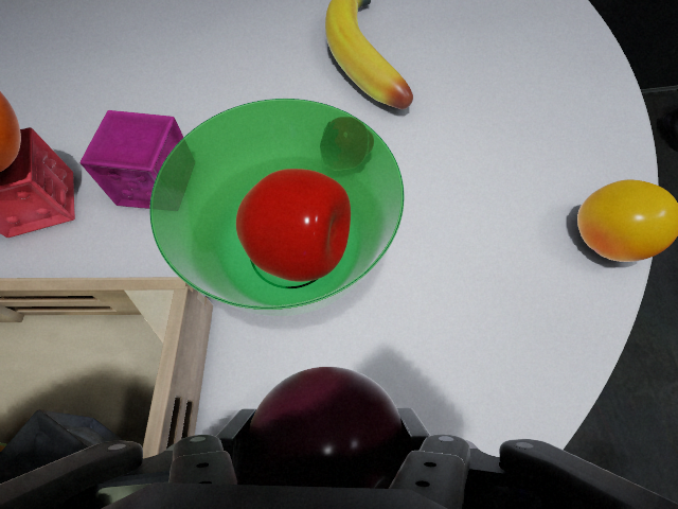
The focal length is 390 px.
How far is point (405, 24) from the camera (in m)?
0.440
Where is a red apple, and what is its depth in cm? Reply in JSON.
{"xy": [296, 246], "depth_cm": 23.8}
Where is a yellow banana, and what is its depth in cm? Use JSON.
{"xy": [358, 63], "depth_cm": 36.5}
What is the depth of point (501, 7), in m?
0.455
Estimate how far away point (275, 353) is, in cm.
27.3
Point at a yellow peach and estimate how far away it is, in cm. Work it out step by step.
Position in the image: (630, 217)
Endpoints: (627, 179), (627, 261)
Size in pixels = 261 − 179 = 82 px
Real size ≈ 6.0 cm
Depth = focal length × real size / size in pixels = 390 × 6.0 / 82 = 28.5 cm
